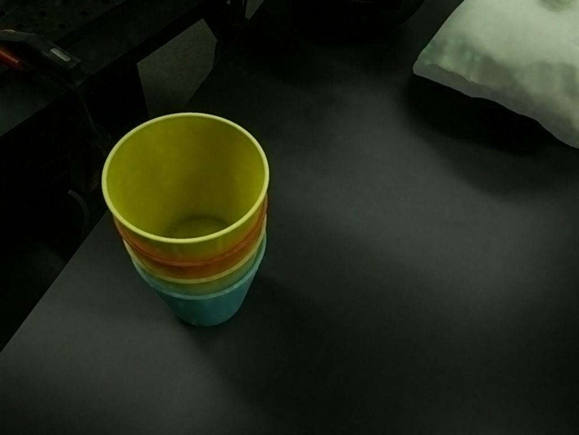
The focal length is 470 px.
**What is the Euclidean distance between the blue cup at column 220, row 303 and point column 515, row 345? Reply in plain English.**
approx 221 millimeters

**What's the distance from my viewpoint to the blue cup at column 220, row 303? Reply in plain English.**
275 millimeters.

**Camera distance of point column 94, row 390? Reply in plain English.**
It's 305 millimeters away.

**How far is point column 305, row 82 from where the picture was taken? Reply in plain English.**
Point column 305, row 82 sits about 470 millimeters away.

**Judge whether point column 515, row 345 lies more than 700 millimeters away from the camera. True or false?**
false

**distance from camera to point column 443, row 13? Reply in plain English.**
Estimated at 548 millimeters.

**Let me check the distance from point column 238, row 273 to point column 364, row 391. Reply in plain English.**
roughly 133 millimeters

**Need depth of point column 209, row 34 from the camera. Reply in plain English.**
1604 millimeters or so.

